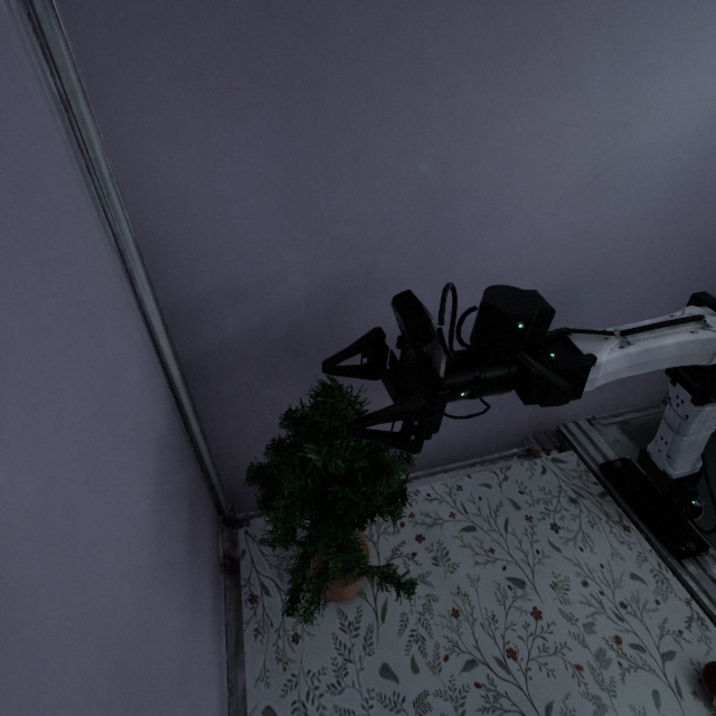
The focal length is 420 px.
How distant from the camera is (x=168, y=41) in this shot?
1.249 feet

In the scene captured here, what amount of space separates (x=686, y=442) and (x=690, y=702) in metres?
0.351

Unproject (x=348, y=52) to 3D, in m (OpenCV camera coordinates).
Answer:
(-0.009, -0.303, 0.418)

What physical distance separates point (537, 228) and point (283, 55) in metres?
0.400

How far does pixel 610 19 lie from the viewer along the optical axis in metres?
0.457

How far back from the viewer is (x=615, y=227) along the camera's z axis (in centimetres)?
64.0

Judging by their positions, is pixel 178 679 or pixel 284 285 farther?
pixel 284 285

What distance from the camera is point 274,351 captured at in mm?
631

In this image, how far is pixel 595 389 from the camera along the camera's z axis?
35.67 inches

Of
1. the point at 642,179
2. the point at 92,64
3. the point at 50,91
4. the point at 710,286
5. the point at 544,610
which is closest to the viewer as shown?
the point at 50,91

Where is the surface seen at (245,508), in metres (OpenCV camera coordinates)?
(-0.231, 0.310, 0.868)

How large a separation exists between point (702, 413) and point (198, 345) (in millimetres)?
699

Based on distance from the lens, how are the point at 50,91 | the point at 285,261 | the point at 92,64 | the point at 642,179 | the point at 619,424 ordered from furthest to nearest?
the point at 619,424 → the point at 642,179 → the point at 285,261 → the point at 92,64 → the point at 50,91

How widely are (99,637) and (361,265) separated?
46.3cm

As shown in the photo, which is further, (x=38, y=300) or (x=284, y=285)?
(x=284, y=285)

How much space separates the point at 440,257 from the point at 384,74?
238 millimetres

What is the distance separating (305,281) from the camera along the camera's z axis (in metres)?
0.569

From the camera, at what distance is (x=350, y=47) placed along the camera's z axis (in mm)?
416

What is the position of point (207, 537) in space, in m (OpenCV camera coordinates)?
(-0.238, 0.284, 0.667)

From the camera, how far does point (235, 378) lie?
2.118 feet

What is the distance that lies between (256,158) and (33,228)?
0.245m

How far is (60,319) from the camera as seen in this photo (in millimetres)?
300

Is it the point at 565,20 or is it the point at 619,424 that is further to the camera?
the point at 619,424
